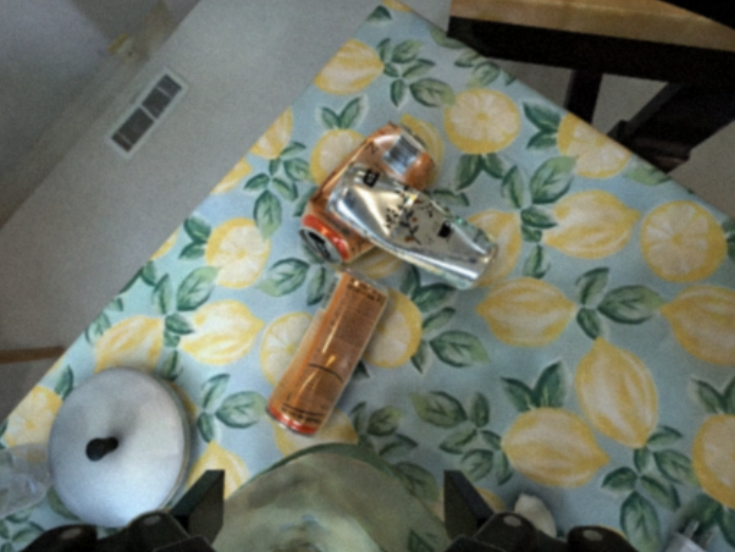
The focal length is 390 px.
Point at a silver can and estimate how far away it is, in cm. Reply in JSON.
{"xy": [431, 248], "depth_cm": 34.1}
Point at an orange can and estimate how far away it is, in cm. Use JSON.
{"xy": [330, 337], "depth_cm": 34.4}
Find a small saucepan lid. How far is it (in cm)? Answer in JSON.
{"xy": [139, 466], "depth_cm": 38.2}
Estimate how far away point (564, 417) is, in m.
0.357
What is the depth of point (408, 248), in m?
0.344
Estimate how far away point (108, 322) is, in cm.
43.4
